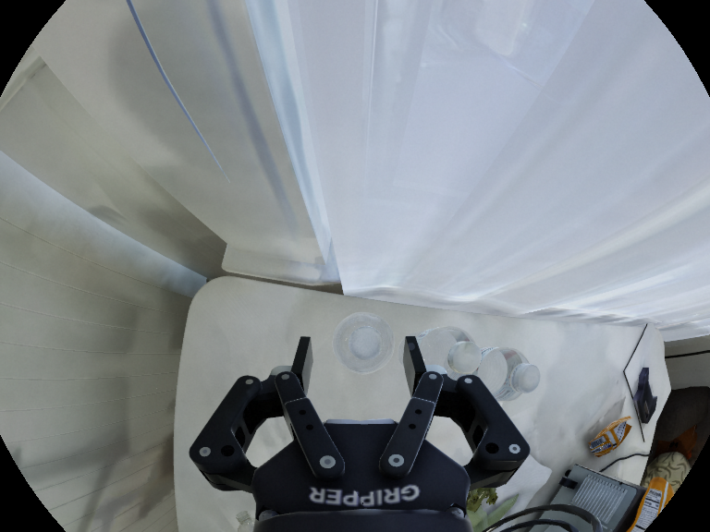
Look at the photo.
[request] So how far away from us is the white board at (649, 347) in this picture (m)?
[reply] 0.376 m
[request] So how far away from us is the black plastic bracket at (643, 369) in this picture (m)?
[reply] 0.354 m
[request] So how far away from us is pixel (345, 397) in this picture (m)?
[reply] 0.380 m
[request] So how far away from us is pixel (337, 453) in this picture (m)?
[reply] 0.083 m
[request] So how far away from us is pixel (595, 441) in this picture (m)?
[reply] 0.308 m
